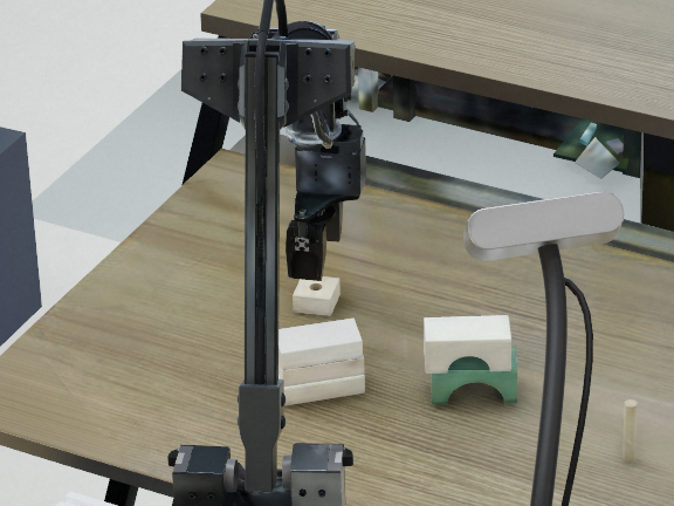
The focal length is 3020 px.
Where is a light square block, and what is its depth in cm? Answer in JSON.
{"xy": [310, 301], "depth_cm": 224.7}
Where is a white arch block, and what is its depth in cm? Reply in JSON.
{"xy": [478, 330], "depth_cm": 212.9}
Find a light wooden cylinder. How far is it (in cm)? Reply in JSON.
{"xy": [630, 414], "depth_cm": 206.9}
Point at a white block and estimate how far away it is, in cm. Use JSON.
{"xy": [307, 342], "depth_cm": 214.3}
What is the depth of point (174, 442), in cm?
212.2
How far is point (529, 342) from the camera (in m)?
2.218
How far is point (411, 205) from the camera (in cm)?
238.0
